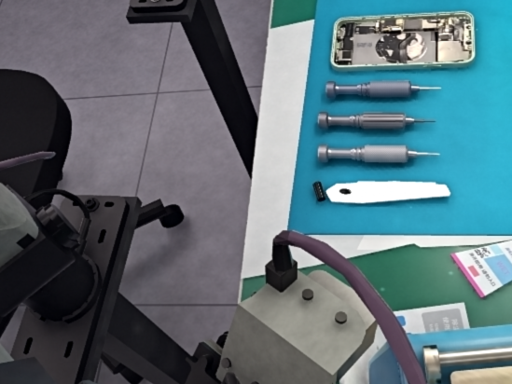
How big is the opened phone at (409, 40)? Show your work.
Real span ≈ 14.8 cm
Endpoints: (332, 43), (474, 39)
Span in pixels = √((474 − 332)² + (43 − 39)²) = 142 px
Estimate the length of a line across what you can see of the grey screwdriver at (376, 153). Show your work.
Real span ≈ 11.1 cm
Endpoints: (318, 153), (437, 153)
Span in pixels = 437 − 318 = 119 px
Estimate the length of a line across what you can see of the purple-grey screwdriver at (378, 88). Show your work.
Real span ≈ 11.3 cm
Endpoints: (326, 89), (441, 88)
Span in pixels = √((441 − 326)² + (89 − 88)²) = 115 px
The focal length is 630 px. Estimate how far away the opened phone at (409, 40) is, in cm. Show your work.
Depth = focal length × real span ÷ span in pixels = 630 × 14.8 ÷ 142 = 65.7 cm
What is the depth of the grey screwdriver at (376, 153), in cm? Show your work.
Depth = focal length × real span ÷ span in pixels = 630 × 11.1 ÷ 119 = 58.8 cm
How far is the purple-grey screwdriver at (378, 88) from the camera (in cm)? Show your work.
Depth = focal length × real span ÷ span in pixels = 630 × 11.3 ÷ 115 = 61.9 cm
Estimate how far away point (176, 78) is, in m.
1.721
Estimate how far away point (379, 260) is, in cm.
55.8
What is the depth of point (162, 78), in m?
1.730
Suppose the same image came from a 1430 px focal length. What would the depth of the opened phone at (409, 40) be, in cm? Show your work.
Depth = focal length × real span ÷ span in pixels = 1430 × 14.8 ÷ 142 = 149.0 cm
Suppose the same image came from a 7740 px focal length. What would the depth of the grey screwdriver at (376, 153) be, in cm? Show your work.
Depth = focal length × real span ÷ span in pixels = 7740 × 11.1 ÷ 119 = 722.0 cm
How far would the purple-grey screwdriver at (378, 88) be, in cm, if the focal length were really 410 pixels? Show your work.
Depth = focal length × real span ÷ span in pixels = 410 × 11.3 ÷ 115 = 40.3 cm
